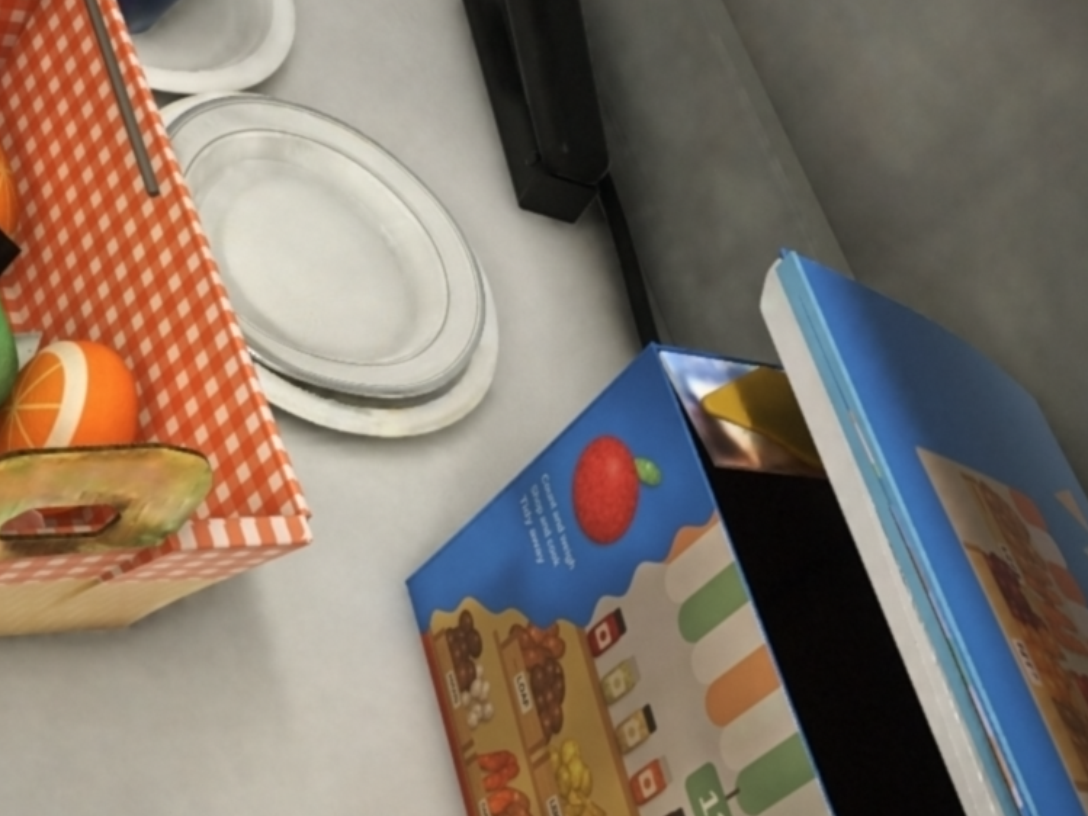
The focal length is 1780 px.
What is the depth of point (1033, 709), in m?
0.478
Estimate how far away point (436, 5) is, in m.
0.933
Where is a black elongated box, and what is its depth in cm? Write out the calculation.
Pixel: (549, 57)
Edge pixels: (488, 96), (593, 67)
Size in the image = sqrt((593 - 488)**2 + (96 - 67)**2) = 109 px
Actual size ~ 5.6 cm
Depth = focal length * actual size / size in the image = 1780 * 5.6 / 109 = 91.4 cm
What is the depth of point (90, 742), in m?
0.562
